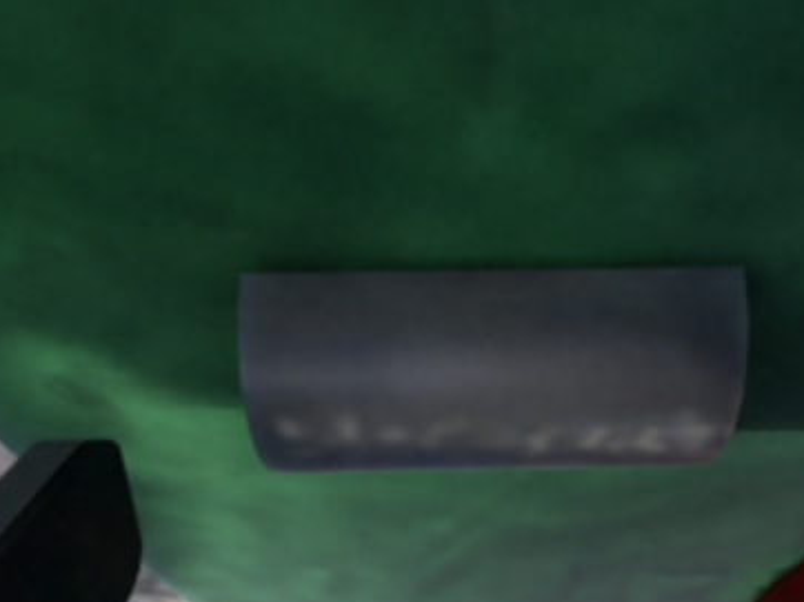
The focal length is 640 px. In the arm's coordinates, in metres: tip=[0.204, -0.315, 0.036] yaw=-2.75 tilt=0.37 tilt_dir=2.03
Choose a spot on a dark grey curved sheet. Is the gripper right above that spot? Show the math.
Dark grey curved sheet: at (383, 403)
Where the gripper would land: (486, 414)
Error right in the image ≈ -0.014 m
Error up in the image ≈ 0.003 m
Image right, in the arm's axes = (cos(yaw), sin(yaw)) = (cos(-2.75), sin(-2.75)) = (-0.924, -0.382)
Image up, in the arm's axes = (-sin(yaw), cos(yaw)) = (0.382, -0.924)
Move = error right × image right + error up × image up = -0.014 × (-0.924, -0.382) + 0.003 × (0.382, -0.924) = (0.014, 0.003) m
New position = tip + move = (0.204, -0.315) + (0.014, 0.003) = (0.218, -0.312) m
Distance to move = √(0.014² + 0.003²) = 0.014 m
Lined up (within 0.02 m)? 0.014 < 0.02, so yes
